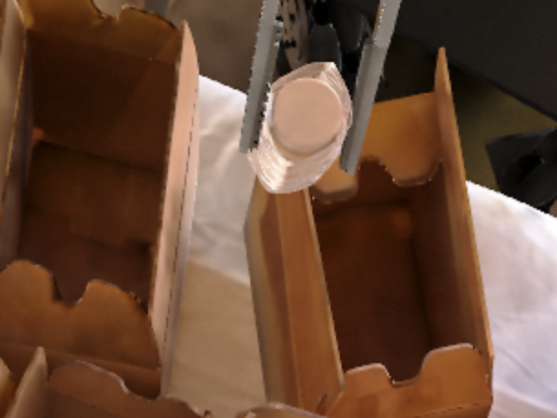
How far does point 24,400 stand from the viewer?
1.16 meters

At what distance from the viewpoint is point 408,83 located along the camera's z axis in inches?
77.70

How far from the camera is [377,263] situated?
1.38 m

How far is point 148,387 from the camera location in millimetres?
1230

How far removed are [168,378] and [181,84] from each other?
0.17 metres

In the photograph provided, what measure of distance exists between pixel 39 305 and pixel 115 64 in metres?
0.16

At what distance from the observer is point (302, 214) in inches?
47.77

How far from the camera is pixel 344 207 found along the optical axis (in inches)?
54.74

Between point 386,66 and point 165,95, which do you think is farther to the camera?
point 386,66

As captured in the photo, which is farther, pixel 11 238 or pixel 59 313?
pixel 11 238

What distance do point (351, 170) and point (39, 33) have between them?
0.31 metres

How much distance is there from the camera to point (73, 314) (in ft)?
3.92

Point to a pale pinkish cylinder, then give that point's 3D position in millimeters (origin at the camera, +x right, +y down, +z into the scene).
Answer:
[302,150], at (10, -24, 1021)

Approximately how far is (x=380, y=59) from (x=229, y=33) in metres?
1.14

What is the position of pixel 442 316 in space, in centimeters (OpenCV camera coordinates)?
(8.6, 5.6, 132.6)

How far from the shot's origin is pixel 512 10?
1.79 m

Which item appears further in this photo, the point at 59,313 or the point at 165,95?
the point at 165,95

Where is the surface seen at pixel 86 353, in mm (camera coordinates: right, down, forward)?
(-92, 69, 1209)
